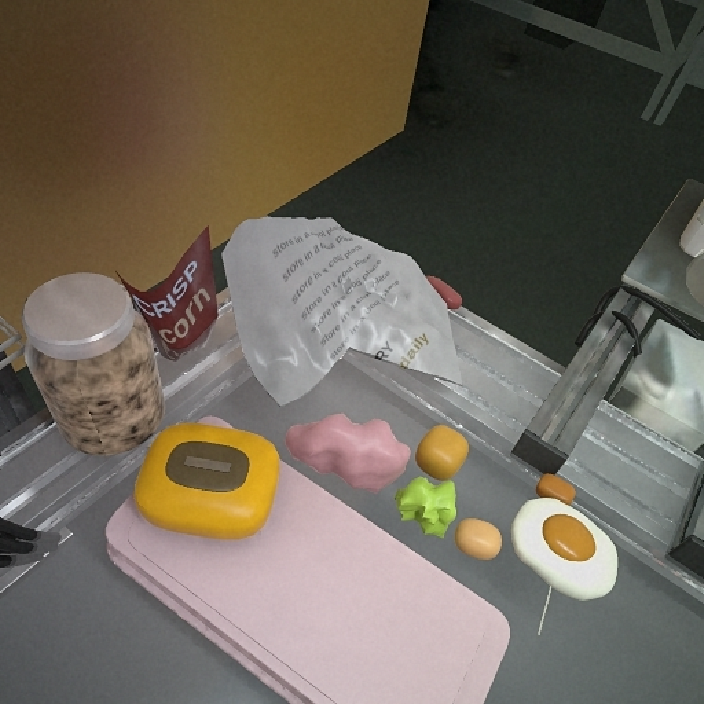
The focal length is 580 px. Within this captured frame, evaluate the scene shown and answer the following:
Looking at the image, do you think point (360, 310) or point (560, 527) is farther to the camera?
point (360, 310)

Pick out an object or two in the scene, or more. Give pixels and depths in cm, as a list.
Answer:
- pink lumpy toy (333, 440): 31.8 cm
- orange-brown toy food (437, 446): 34.3 cm
- toy bun (486, 543): 31.6 cm
- red snack bag (183, 315): 36.7 cm
- toy fried egg (585, 561): 31.1 cm
- yellow rounded case (209, 476): 28.0 cm

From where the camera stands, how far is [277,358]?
0.383 metres

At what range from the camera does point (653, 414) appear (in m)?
0.400

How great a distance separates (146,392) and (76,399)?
3.8cm

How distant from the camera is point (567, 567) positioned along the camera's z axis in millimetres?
309

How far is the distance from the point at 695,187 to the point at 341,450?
0.471m

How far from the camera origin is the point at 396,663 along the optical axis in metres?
0.262

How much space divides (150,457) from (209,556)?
5.7 cm

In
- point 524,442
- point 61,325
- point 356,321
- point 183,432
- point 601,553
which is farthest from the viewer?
point 356,321

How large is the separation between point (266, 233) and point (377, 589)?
0.700 feet

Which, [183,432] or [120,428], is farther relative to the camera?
[120,428]

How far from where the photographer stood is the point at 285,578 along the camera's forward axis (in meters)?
0.281

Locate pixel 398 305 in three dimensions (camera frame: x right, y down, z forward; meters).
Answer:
(0.032, -0.032, 0.408)

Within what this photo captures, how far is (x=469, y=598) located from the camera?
285mm

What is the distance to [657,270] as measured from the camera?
1.548 feet

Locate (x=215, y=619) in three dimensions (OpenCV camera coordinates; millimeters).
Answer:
(-63, 123, 266)

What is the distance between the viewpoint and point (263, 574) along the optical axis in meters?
0.281
